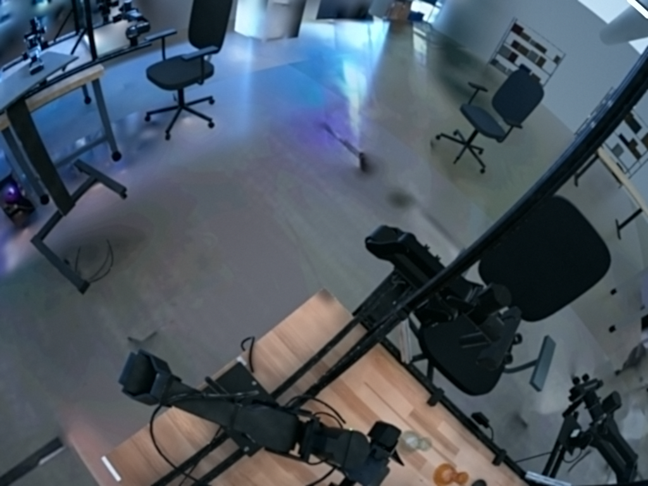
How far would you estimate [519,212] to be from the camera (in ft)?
1.017

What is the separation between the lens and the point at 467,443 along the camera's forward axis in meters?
0.652

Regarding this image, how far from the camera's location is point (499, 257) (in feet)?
3.717

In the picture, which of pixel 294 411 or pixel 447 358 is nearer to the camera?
pixel 294 411

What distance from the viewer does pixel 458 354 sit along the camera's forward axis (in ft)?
3.653

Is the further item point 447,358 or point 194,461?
point 447,358

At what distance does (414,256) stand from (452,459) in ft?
1.940

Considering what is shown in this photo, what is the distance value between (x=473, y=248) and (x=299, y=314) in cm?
50.0

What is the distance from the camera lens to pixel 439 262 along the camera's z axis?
69.7 cm

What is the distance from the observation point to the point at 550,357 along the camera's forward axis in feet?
3.124

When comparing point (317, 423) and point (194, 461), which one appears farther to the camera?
point (194, 461)

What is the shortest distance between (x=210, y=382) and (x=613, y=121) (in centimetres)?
79.0

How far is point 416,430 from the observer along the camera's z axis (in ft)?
2.153

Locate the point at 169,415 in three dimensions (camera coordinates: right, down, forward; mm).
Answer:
(-359, 400, 546)

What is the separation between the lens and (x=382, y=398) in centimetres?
69.0

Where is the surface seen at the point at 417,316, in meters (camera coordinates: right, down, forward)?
(0.270, 0.210, 0.810)

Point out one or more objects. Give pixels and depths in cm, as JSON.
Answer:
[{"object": "amber glass container", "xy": [448, 475], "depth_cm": 55.6}]

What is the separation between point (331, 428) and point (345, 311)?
43.5 centimetres
